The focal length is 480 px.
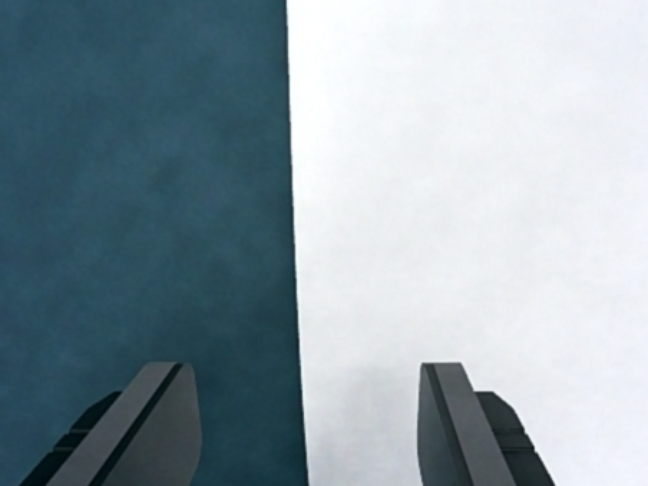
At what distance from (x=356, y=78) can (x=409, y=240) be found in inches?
1.69

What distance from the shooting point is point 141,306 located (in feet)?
0.467

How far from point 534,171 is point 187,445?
0.101 metres

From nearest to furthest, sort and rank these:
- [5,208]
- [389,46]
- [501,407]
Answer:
[501,407]
[389,46]
[5,208]

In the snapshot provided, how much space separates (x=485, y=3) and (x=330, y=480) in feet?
0.470

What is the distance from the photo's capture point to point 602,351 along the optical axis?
0.443ft

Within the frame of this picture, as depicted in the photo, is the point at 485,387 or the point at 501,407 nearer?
the point at 501,407

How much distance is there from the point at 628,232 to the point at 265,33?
0.106 m

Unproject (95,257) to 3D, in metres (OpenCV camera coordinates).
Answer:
(-0.063, 0.004, 0.139)

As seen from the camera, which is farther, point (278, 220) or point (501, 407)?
point (278, 220)

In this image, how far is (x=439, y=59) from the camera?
0.378 feet

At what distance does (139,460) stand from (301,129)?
0.082m

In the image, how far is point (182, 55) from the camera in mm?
122

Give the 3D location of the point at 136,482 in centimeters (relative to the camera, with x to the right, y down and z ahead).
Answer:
(-2.6, 3.3, 6.7)

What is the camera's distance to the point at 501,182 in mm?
123

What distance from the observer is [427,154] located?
12.2cm

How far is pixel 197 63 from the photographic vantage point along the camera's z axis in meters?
0.122

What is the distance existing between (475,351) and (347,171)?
0.211ft

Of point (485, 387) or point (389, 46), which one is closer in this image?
point (389, 46)

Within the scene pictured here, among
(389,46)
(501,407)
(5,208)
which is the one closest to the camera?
(501,407)

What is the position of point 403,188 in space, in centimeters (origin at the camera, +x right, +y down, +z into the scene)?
(2.1, -1.4, 12.5)

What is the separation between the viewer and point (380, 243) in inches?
5.10

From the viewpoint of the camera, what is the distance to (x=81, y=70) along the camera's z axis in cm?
12.4
